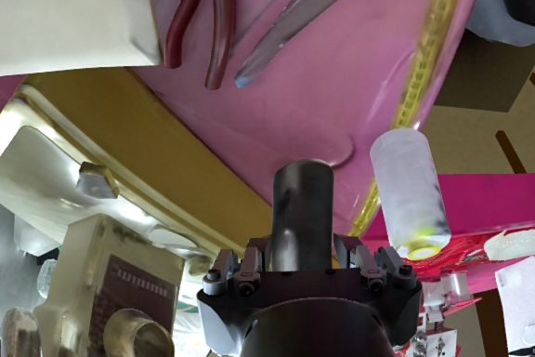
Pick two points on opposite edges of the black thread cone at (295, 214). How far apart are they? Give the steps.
Real span ≈ 4.6 cm
Edges: (272, 214), (332, 215)
Span in pixels = √((332 - 272)² + (215 - 214)²) = 60 px
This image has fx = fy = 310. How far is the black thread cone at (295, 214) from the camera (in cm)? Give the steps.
Distance = focal length × real span / span in pixels = 310 × 4.6 / 60 = 23.8 cm
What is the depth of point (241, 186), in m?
0.303
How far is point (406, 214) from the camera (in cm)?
20.8
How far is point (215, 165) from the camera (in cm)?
27.4
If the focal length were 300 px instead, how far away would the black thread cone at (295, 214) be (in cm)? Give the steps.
Distance = focal length × real span / span in pixels = 300 × 4.6 / 60 = 23.0 cm
